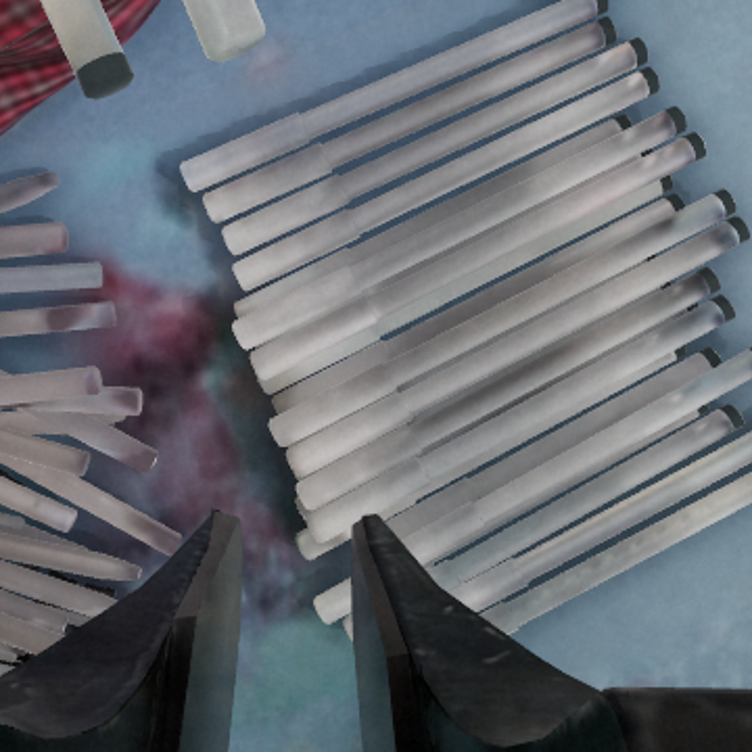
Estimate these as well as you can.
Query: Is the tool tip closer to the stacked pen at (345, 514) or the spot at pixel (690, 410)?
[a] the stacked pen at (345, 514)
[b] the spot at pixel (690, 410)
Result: a
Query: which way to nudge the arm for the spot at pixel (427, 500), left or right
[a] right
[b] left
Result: a
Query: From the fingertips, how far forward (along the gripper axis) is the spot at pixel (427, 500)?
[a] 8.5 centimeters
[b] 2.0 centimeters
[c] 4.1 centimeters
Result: a
